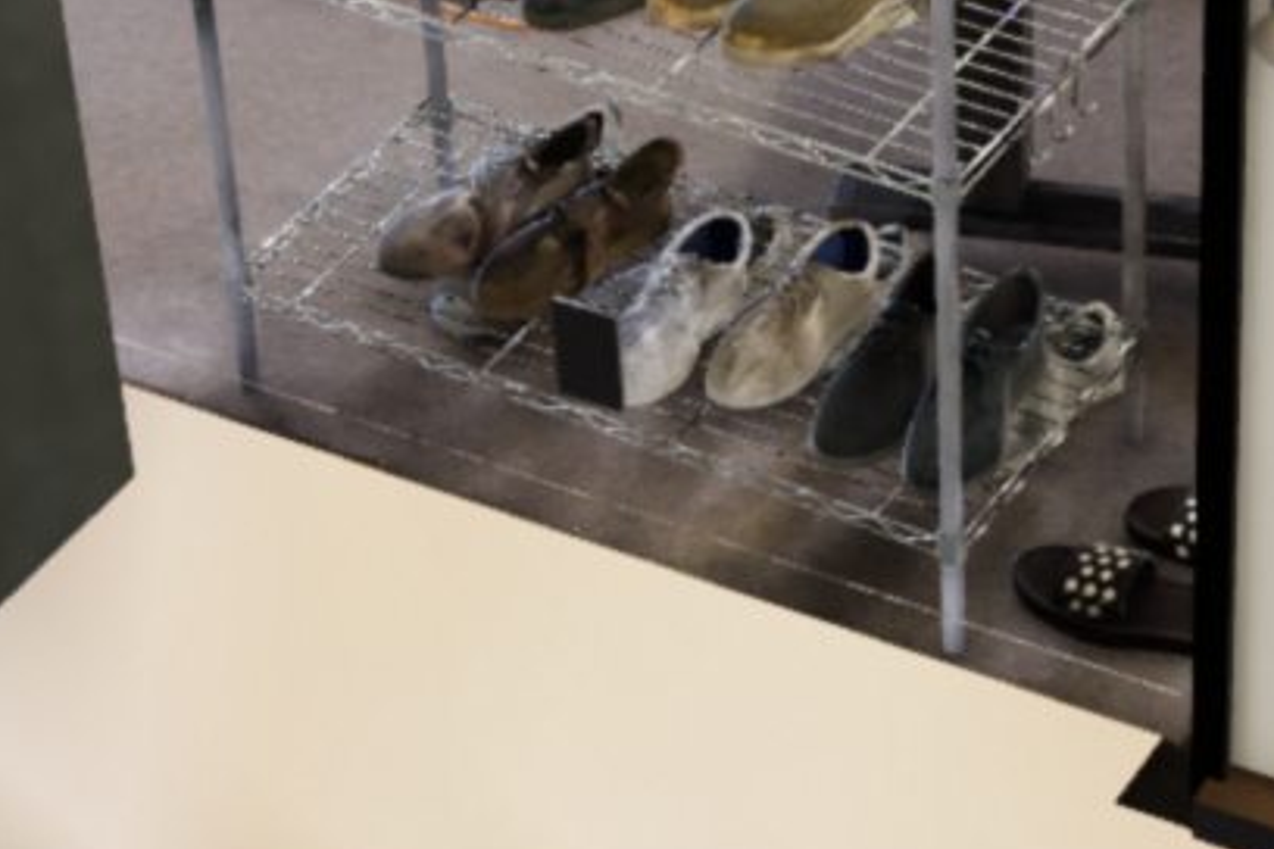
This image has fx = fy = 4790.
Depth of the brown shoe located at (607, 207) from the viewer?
~5.1 m

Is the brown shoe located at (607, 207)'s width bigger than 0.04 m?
yes

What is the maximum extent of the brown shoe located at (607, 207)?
~0.3 m

